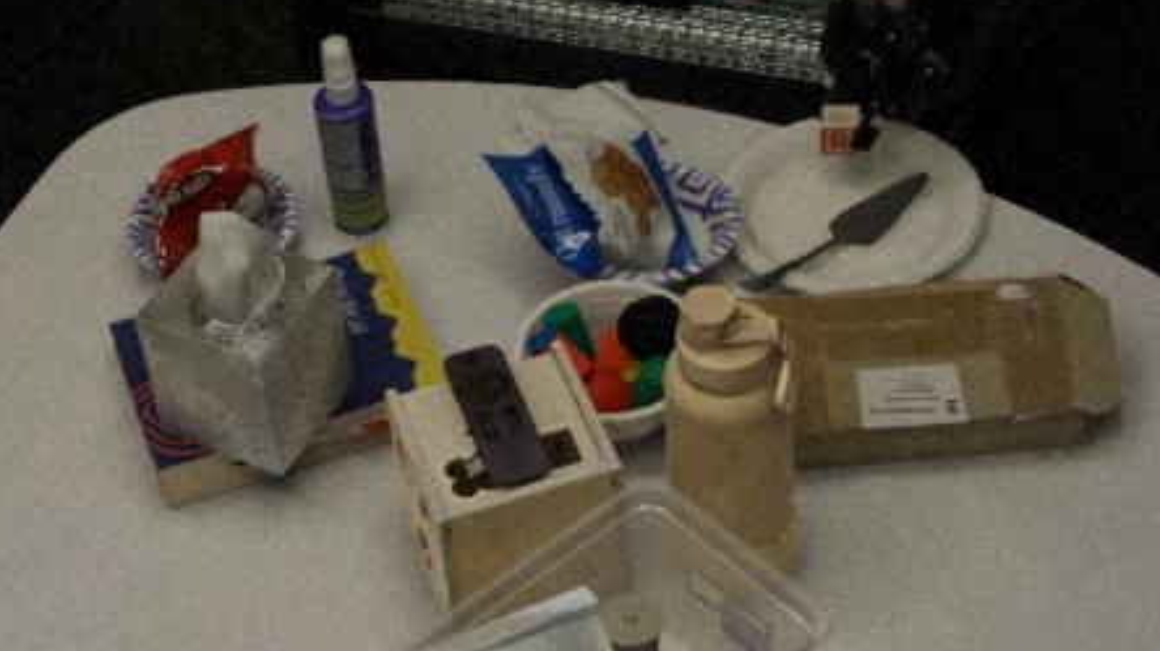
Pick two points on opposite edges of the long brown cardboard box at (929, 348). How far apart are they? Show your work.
Actual size ≈ 13.6 cm
Endpoints: (924, 282), (939, 456)
Size in the image = √((939 − 924)² + (456 − 282)²) = 175 px
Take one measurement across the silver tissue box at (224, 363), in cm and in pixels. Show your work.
Actual size ≈ 15.7 cm
Endpoints: (149, 376), (347, 342)
Size in the image = √((347 − 149)² + (376 − 342)²) = 201 px
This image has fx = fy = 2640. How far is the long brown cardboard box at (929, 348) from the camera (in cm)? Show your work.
Depth = focal length × actual size ÷ size in the image = 2640 × 13.6 ÷ 175 = 205.2 cm
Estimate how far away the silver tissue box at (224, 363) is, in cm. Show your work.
Depth = focal length × actual size ÷ size in the image = 2640 × 15.7 ÷ 201 = 206.2 cm
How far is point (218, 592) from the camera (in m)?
2.032
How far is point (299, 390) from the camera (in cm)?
203.0
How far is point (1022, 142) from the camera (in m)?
3.439
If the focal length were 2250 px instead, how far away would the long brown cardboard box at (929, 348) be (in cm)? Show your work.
Depth = focal length × actual size ÷ size in the image = 2250 × 13.6 ÷ 175 = 174.9 cm
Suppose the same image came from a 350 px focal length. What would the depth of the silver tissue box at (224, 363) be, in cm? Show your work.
Depth = focal length × actual size ÷ size in the image = 350 × 15.7 ÷ 201 = 27.3 cm
